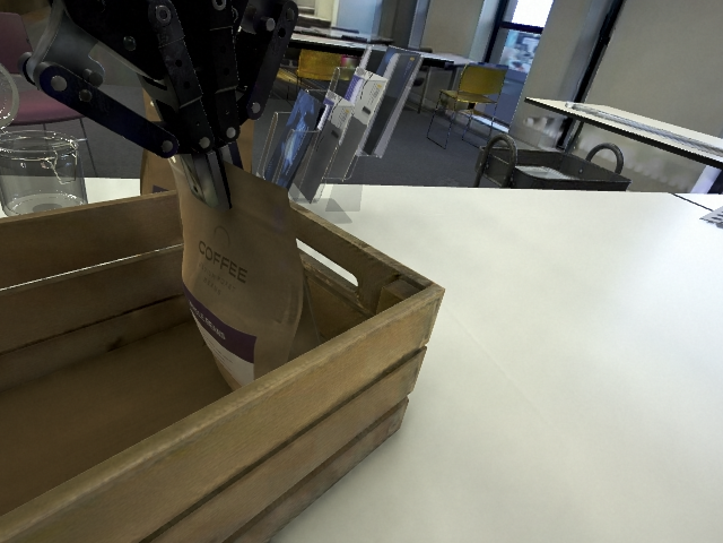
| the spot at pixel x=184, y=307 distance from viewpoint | 40.3 centimetres |
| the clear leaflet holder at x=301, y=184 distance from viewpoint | 61.5 centimetres |
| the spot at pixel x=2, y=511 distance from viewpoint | 24.6 centimetres |
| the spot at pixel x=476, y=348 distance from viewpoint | 46.8 centimetres |
